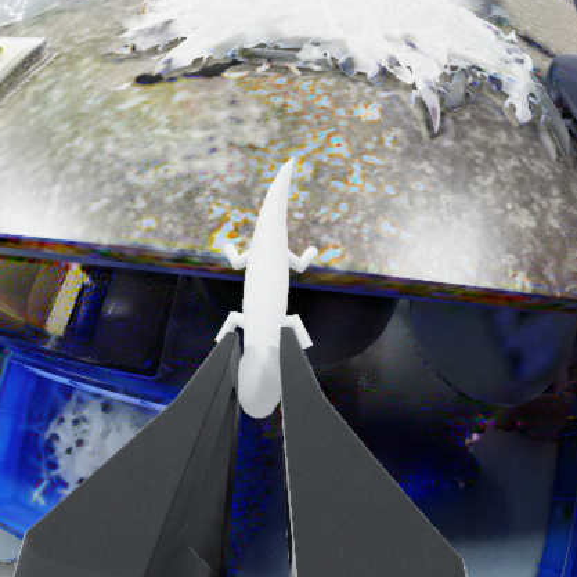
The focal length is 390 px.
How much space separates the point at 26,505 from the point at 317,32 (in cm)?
114.6

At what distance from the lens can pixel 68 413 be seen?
2.748ft

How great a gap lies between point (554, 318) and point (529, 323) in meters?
0.050

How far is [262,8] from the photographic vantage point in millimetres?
255

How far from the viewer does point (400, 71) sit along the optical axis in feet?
0.793

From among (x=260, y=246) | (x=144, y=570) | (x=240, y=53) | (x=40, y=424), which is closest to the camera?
(x=144, y=570)

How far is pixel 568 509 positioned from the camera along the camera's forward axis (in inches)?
26.47

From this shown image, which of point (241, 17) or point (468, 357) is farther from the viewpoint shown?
point (468, 357)

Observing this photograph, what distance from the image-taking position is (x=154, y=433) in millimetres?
62

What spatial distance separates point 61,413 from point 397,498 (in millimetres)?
1044

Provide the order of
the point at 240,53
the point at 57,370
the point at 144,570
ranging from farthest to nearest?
the point at 57,370 → the point at 240,53 → the point at 144,570

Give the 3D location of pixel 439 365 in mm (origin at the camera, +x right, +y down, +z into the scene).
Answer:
(318, 164, 777)

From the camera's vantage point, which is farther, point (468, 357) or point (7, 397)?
point (7, 397)

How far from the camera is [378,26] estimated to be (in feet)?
0.848

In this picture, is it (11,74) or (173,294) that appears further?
(173,294)

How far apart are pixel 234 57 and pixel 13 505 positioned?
110.0 cm

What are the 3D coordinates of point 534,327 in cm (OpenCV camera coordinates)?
(45.4, 7.3, 62.4)

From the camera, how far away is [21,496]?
0.759 m

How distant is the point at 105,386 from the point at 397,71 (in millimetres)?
771

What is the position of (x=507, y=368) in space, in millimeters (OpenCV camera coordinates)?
(417, 155, 660)

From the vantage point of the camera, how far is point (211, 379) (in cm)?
8.0

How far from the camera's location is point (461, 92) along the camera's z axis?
242 millimetres

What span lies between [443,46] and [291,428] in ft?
1.017
